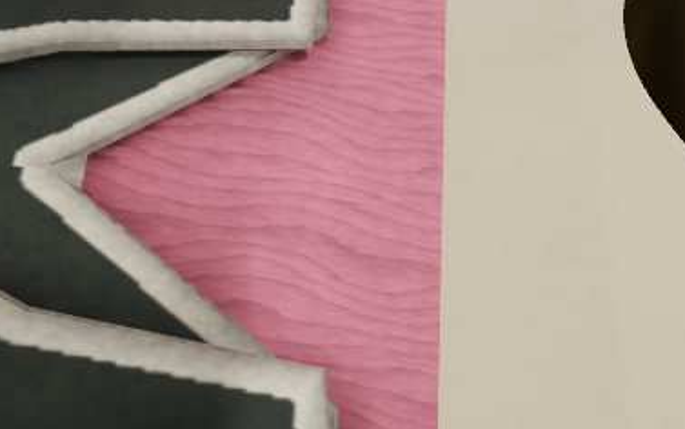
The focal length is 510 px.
The camera sees point column 318, row 122 at a depth of 14.7 cm.
Looking through the camera, point column 82, row 368 is about 10.2 cm away.
The range from the camera to point column 347, row 82 is 15.4 cm.
Point column 398, row 409 sits 12.2 cm from the camera.
Point column 158, row 279 appears at a camera distance of 11.6 cm.
A string stretched from point column 347, row 82 to point column 186, row 269 would measure 7.3 cm.
Along the camera's viewing axis, point column 186, row 269 is 12.3 cm out.
Point column 317, row 404 appears at a camera distance of 10.9 cm.
